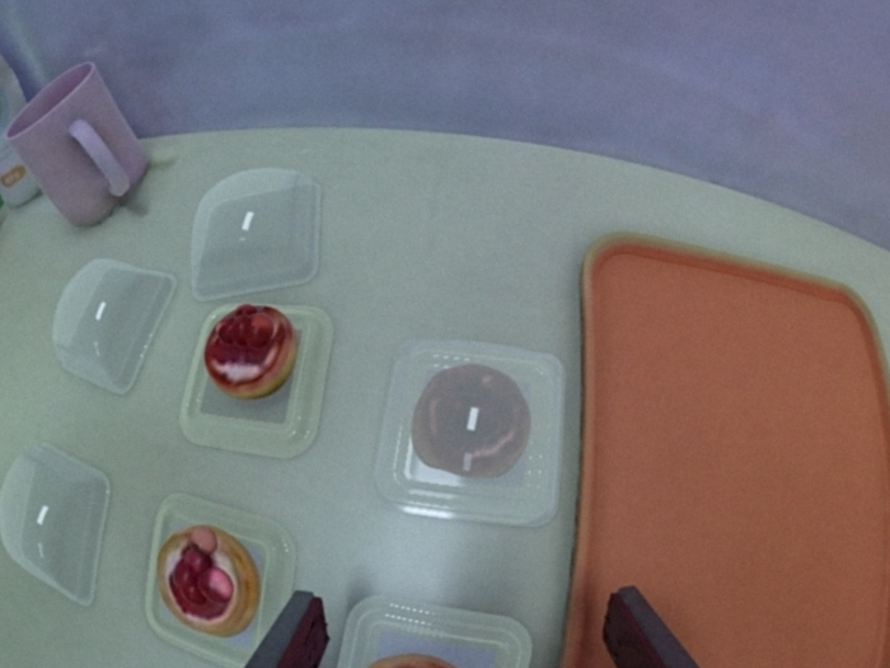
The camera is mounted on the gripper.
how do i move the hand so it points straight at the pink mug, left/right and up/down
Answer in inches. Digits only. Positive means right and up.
(-9.2, 8.2)

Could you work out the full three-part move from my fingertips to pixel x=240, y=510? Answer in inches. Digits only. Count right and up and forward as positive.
(-3.5, 0.1, 2.2)

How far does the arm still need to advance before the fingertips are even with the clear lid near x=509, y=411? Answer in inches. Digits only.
1.6

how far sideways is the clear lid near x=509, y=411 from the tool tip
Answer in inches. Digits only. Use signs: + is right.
0.6

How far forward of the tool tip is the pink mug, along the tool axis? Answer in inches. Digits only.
2.5

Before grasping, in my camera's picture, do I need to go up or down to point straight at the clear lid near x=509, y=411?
up

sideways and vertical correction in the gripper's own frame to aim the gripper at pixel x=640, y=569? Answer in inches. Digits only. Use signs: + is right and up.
(2.7, -0.6)

